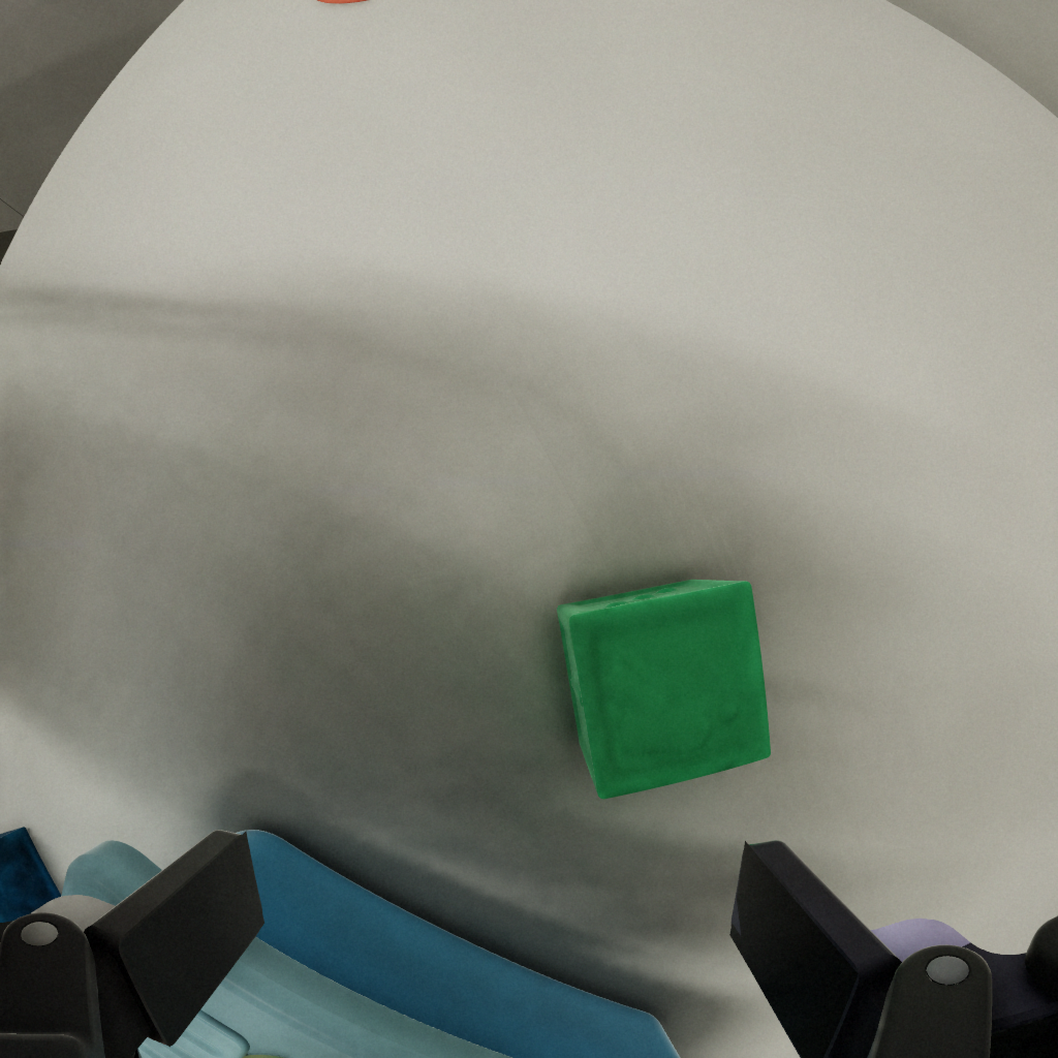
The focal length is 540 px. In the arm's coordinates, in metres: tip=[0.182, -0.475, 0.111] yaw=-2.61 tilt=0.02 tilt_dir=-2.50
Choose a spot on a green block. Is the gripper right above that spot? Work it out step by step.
Green block: pixel (650, 671)
Spot straight below the gripper: (507, 721)
Offset right in the picture ≈ 0.041 m
Offset up in the picture ≈ 0.028 m
Picture right, in the arm's axes = (cos(yaw), sin(yaw)) = (cos(-2.61), sin(-2.61)) = (-0.862, -0.507)
Picture up, in the arm's axes = (-sin(yaw), cos(yaw)) = (0.507, -0.862)
Move = offset right · picture right + offset up · picture up = 0.041 · (-0.862, -0.507) + 0.028 · (0.507, -0.862) = (-0.021, -0.045) m
Target = tip + move = (0.182, -0.475) + (-0.021, -0.045) = (0.161, -0.520) m
Length of the move = √((-0.021)² + (-0.045)²) = 0.050 m
Lined up (within 0.02 m)? 0.050 ≥ 0.02, so no
